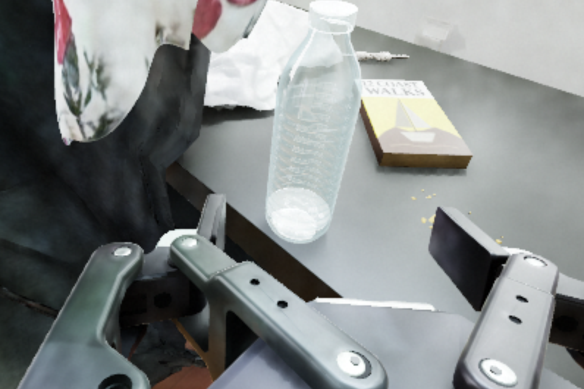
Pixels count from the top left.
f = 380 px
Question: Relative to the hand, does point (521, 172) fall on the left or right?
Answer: right

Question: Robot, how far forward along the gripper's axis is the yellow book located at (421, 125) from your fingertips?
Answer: 30.9 centimeters

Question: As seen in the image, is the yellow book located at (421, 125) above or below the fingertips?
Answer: above

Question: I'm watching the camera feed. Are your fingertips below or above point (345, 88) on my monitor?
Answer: below

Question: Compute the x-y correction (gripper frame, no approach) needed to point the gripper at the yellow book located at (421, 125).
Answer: right 17.0 centimeters; down 3.5 centimeters

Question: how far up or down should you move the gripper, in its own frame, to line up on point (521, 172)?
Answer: down 7.7 centimeters

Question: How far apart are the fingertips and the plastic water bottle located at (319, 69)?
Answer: 10.5 centimeters

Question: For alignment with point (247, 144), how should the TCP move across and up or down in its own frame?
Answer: left 4.5 centimeters; down 5.5 centimeters

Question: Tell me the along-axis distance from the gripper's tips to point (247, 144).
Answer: 28.3 centimeters

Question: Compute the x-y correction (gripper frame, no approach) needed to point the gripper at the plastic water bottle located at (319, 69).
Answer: right 0.8 centimeters; up 5.2 centimeters

